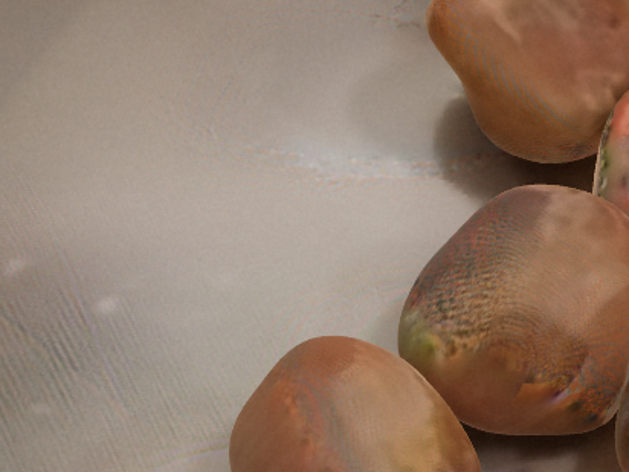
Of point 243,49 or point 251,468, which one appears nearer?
point 251,468

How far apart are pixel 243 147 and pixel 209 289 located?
4.33 inches

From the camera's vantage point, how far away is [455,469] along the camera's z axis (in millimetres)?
1966

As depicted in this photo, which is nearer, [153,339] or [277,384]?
[277,384]

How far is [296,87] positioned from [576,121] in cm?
20.8

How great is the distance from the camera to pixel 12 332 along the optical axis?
2126 millimetres

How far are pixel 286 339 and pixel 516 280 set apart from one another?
0.171 meters

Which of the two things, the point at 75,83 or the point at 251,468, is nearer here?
the point at 251,468

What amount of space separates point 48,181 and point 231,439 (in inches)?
10.39

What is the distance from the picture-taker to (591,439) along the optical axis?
2068 millimetres

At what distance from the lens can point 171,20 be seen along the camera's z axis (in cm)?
225.8

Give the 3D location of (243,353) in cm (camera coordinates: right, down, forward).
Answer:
(-4.4, 7.2, 211.1)

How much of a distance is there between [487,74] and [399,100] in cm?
11.2

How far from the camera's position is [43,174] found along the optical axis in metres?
2.192

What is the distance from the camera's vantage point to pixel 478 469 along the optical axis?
1.990 meters

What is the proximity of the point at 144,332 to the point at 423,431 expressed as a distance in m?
0.237

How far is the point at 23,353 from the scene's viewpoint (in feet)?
6.946

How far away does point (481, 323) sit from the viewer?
79.48 inches

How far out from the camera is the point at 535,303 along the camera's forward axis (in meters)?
2.004

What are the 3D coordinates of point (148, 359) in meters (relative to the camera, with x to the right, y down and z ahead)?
(-0.102, 0.076, 2.111)

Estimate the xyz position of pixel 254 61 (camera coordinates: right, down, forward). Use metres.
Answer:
(-0.039, -0.114, 2.236)
